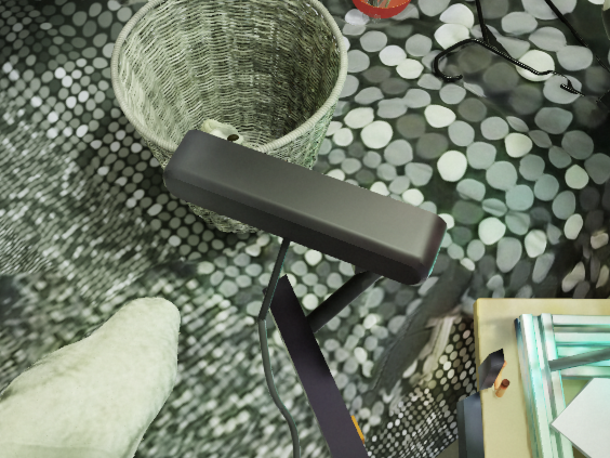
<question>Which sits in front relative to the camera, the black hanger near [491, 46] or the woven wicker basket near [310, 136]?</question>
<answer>The woven wicker basket.</answer>
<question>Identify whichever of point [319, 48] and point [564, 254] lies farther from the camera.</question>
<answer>Point [564, 254].</answer>
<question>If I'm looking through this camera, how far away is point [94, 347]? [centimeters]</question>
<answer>87.0 cm.</answer>
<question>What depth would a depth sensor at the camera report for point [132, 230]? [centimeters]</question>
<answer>100.1 cm.</answer>
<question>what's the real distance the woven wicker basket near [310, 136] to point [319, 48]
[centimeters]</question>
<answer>13.8 cm.</answer>
